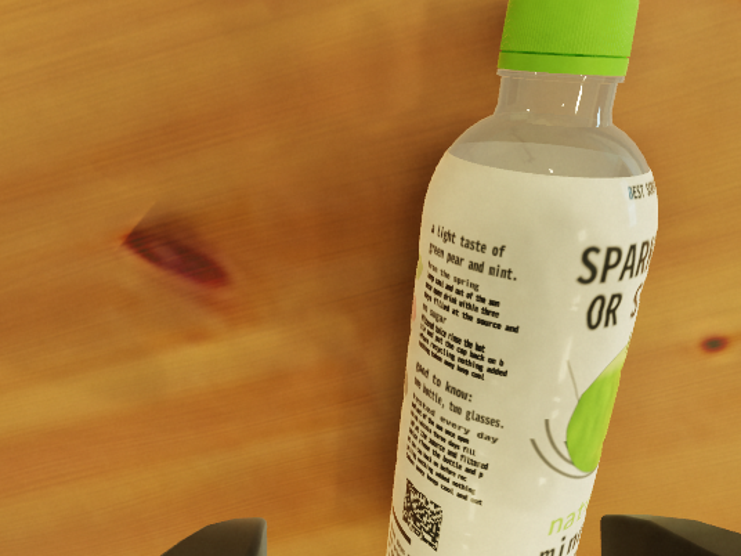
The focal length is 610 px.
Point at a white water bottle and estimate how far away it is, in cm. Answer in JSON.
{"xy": [477, 400], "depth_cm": 16.1}
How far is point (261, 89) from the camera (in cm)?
18.4
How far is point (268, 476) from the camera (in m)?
0.24
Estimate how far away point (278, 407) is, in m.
0.23
